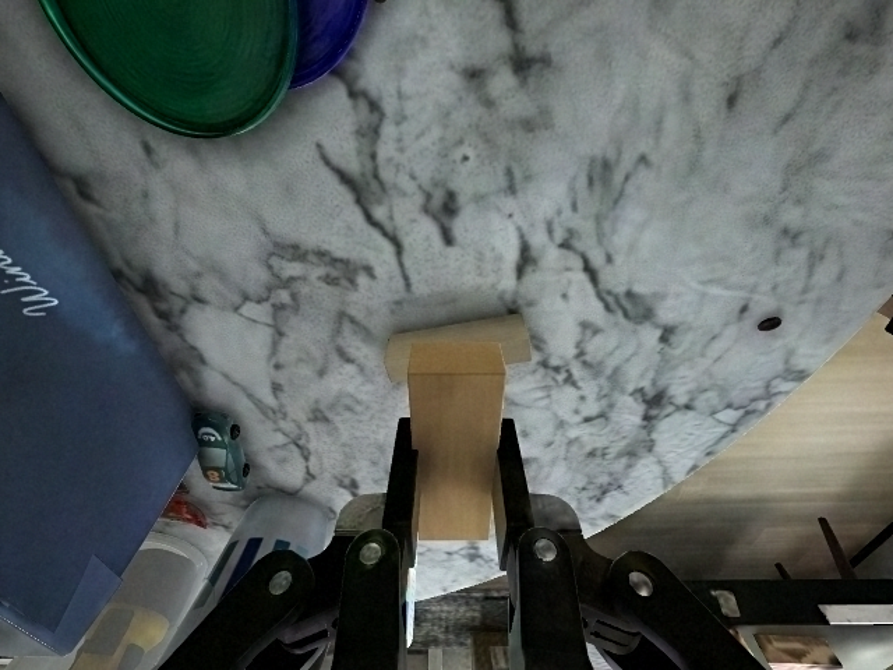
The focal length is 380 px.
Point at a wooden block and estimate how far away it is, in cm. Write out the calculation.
Position in the image: (440, 397)
Endpoints: (411, 441), (499, 441)
Size in the image = 499 - 411 = 88 px
Physical size ~ 2.5 cm
Distance = focal length * physical size / size in the image = 380 * 2.5 / 88 = 10.8 cm
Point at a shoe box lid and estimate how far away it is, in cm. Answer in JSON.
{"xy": [14, 623], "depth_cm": 14.4}
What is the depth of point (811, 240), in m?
0.185
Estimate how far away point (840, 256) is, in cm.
19.0
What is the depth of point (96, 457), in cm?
17.6
